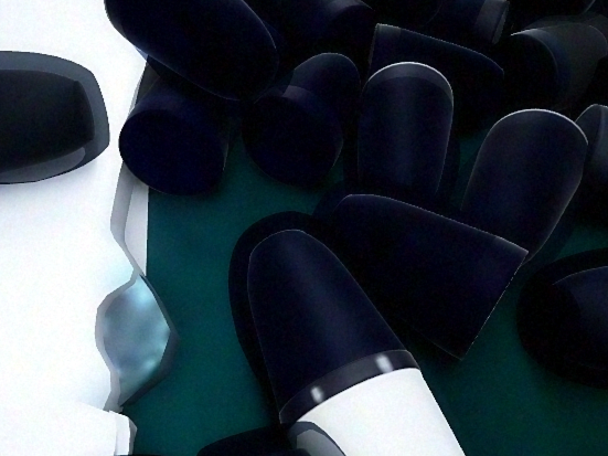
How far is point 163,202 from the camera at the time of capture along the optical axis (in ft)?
0.611

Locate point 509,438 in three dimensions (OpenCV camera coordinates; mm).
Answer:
(58, 60, 135)

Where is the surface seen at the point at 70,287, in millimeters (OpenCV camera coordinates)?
(-70, 18, 148)

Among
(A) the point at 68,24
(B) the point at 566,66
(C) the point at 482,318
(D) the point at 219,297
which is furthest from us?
(A) the point at 68,24

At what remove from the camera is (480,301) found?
0.127m

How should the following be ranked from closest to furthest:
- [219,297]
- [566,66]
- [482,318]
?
1. [482,318]
2. [219,297]
3. [566,66]

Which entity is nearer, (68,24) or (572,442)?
(572,442)

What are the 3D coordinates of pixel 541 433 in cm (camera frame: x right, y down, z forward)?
(6.7, 5.9, 13.7)

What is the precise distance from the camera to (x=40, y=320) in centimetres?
14.0

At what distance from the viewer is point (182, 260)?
169mm

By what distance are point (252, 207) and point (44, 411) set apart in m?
0.097

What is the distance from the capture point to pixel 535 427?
13.8 cm

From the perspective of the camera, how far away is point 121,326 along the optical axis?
144 millimetres

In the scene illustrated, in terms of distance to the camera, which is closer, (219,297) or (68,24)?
(219,297)

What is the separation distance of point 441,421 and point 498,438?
4.0cm

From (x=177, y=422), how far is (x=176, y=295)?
4.2 cm

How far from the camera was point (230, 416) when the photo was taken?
0.135 metres

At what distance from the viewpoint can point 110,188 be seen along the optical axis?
0.174 m

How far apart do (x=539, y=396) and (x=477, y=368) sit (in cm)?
1.9

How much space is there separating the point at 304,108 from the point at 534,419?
0.392ft

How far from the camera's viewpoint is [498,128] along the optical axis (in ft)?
0.594
